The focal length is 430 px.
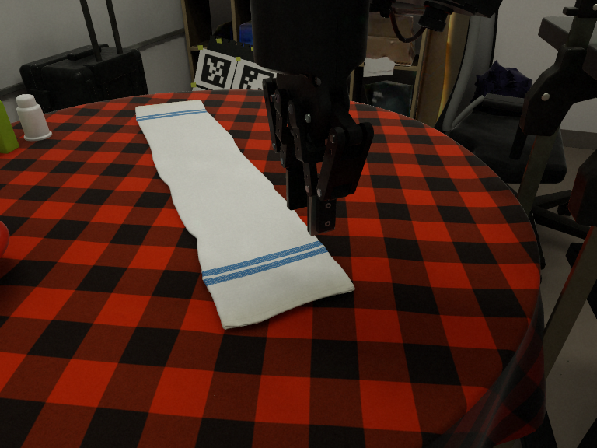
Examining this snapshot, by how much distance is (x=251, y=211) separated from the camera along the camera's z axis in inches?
21.61

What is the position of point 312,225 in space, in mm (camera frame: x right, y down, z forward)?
(11, 1, 333)

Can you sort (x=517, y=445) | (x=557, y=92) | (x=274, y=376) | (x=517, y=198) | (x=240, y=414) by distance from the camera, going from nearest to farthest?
(x=240, y=414) < (x=274, y=376) < (x=557, y=92) < (x=517, y=198) < (x=517, y=445)

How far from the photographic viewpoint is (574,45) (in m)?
0.48

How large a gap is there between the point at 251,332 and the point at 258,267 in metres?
0.09

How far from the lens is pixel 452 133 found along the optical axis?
1483 mm

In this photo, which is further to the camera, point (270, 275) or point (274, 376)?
point (270, 275)

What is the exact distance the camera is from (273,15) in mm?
248

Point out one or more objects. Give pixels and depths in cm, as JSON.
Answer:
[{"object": "white container", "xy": [29, 110], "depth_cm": 72.4}, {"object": "white towel", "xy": [245, 279], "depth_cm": 44.0}]

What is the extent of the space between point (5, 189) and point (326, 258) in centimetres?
47.2

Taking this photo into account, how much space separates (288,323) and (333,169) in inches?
7.11

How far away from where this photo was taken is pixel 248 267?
454mm

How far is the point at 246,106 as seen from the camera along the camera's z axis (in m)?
0.91

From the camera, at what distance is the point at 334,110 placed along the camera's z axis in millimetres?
267

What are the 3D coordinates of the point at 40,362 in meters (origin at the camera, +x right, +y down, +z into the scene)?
(-0.215, 0.116, 0.359)

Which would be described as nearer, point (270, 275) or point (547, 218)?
point (270, 275)

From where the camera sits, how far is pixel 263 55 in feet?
0.88

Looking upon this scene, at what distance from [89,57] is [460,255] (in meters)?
1.70
